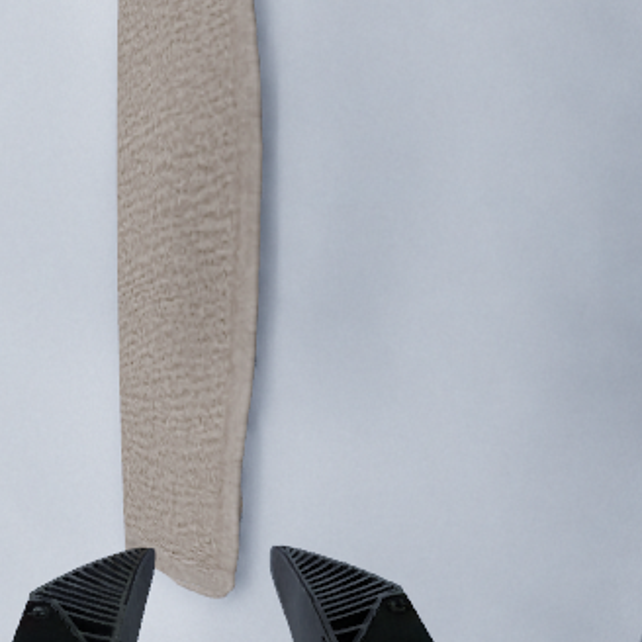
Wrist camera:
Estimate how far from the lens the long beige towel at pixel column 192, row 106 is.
I'd estimate 27.0 cm.
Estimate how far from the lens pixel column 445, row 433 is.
I'd estimate 25.2 cm.
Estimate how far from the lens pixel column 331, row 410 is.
I'd estimate 27.2 cm.
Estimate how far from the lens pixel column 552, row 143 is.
I'd estimate 22.1 cm.
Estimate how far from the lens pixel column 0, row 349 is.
I'd estimate 36.7 cm.
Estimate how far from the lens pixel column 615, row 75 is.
I'd estimate 20.6 cm.
